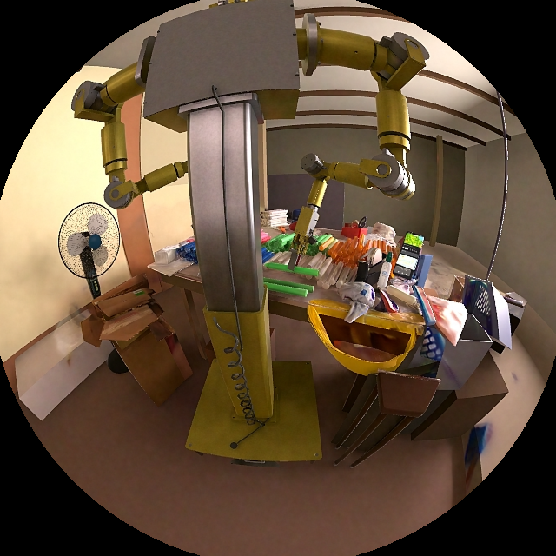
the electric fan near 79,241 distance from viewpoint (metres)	0.71
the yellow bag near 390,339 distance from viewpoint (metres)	0.50
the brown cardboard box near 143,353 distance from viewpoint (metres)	0.79
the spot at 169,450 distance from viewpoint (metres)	0.63
